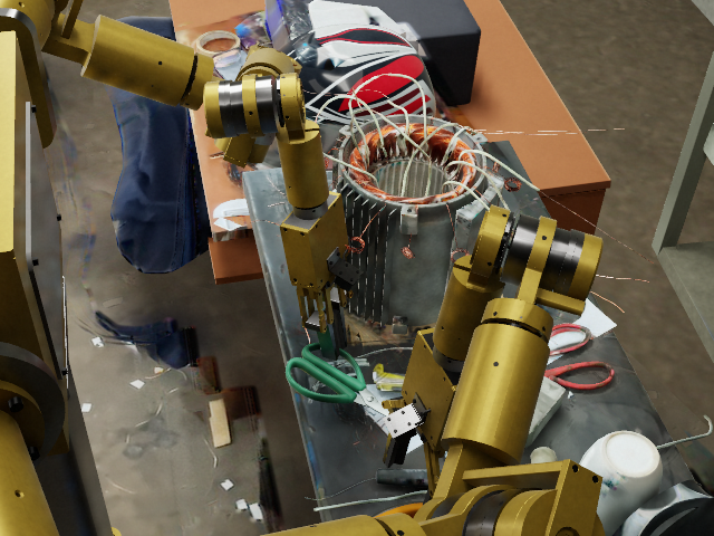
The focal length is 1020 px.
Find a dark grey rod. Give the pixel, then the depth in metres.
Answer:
(417, 479), 1.275 metres

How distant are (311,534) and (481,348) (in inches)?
9.74

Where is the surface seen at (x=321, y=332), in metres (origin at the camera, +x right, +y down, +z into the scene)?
(-0.045, 0.081, 1.297)

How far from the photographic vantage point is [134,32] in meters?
1.297

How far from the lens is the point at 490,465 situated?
0.816 meters

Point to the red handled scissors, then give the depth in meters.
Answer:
(579,386), 1.400 meters

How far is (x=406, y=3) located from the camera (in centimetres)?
206.5

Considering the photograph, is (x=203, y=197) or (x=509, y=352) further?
(x=203, y=197)

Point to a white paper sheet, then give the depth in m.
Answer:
[596, 316], 1.506 m

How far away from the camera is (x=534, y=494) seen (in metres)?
0.692

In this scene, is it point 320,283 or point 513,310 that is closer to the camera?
point 513,310

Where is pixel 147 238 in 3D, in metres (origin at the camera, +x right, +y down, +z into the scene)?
(-0.445, -0.063, 2.172)

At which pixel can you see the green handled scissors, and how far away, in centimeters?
(335, 379), 133.2 centimeters

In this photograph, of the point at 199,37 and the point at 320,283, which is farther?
the point at 199,37

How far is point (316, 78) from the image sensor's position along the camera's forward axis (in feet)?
5.632

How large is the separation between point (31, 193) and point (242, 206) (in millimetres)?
999

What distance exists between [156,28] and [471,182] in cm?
130.2

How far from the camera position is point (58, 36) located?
1269mm

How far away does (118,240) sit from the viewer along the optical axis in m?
2.217

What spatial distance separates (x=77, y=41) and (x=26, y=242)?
53.5cm

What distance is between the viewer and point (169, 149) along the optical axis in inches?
82.94
